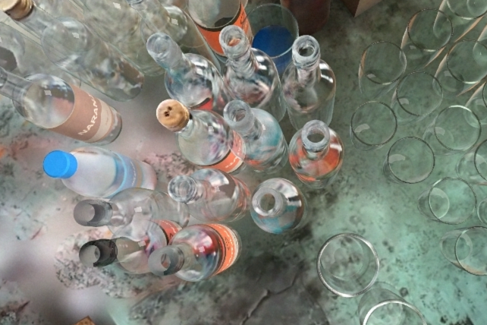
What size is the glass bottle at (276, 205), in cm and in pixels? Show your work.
True size: about 6.5 cm
Opposite edges: (252, 218), (302, 193)
Size in pixels = sqrt((302 - 252)^2 + (218 - 193)^2) = 56 px
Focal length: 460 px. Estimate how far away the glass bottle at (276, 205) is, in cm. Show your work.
Distance from the camera = focal length * true size / size in pixels = 460 * 6.5 / 56 = 53.4 cm
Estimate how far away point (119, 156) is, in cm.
59.7
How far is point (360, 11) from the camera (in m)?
0.72
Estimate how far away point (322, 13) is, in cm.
66.6
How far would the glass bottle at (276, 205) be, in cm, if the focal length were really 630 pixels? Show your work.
Distance from the camera = focal length * true size / size in pixels = 630 * 6.5 / 56 = 73.1 cm
